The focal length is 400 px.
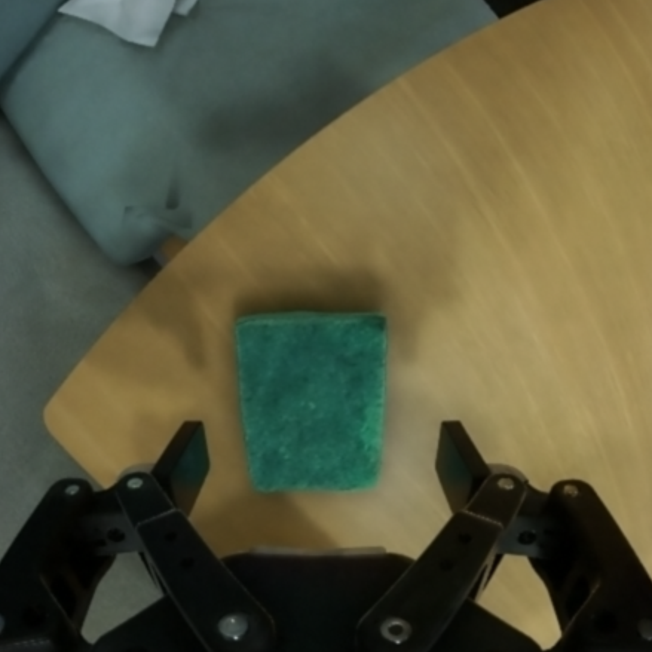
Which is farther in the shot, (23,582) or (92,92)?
(92,92)

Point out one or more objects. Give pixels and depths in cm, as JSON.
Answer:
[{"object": "green sponge", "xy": [337, 440], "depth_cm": 16.4}, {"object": "white tissue", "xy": [119, 5], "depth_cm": 34.5}]

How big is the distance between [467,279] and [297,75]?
387 mm

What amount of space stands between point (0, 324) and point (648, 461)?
53.9 cm

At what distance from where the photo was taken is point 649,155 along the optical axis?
0.153 m

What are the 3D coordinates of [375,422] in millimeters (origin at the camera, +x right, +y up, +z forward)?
(21, -41, 164)

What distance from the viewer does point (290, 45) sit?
402 millimetres

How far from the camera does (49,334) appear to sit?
33.6 cm

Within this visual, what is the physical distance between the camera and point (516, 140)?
15.4cm

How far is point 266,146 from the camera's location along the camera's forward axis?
1.453ft

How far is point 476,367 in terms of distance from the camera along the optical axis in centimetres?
17.8

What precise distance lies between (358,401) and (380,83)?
41.8 centimetres

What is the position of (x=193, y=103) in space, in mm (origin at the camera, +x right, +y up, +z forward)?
(-162, 279, 423)

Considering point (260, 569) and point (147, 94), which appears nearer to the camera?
point (260, 569)

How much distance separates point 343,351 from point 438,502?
0.356 ft

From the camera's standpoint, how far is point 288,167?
0.512ft

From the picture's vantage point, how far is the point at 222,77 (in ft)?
1.357
